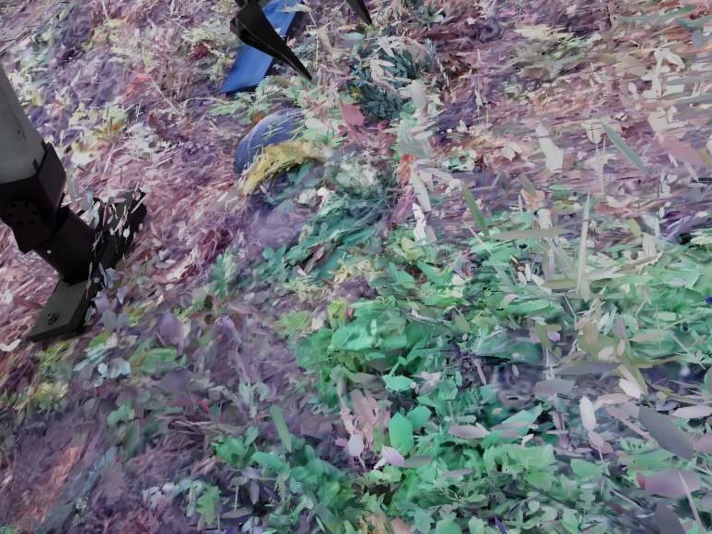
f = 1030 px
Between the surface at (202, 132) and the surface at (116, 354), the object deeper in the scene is the surface at (202, 132).
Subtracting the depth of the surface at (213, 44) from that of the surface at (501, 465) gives -68.8cm.
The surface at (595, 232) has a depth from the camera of 71.7cm.
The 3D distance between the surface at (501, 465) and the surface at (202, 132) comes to 78.3cm.
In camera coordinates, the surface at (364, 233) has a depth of 91.7cm.
